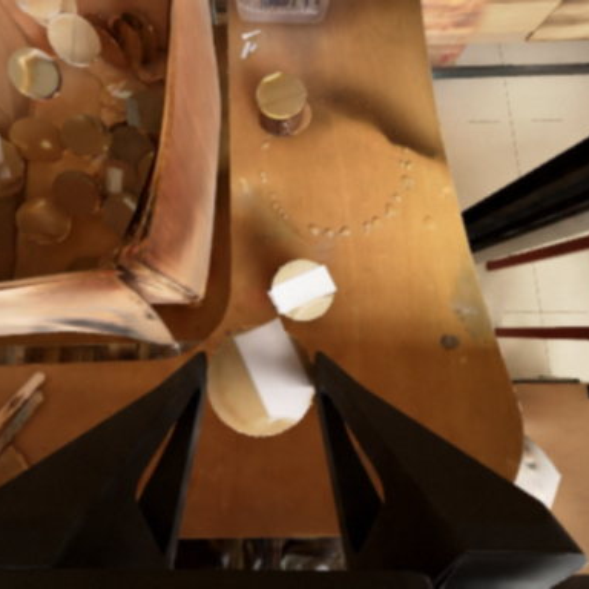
Could you tell me the width of the tan disc at (259,376), in mm?
50 millimetres
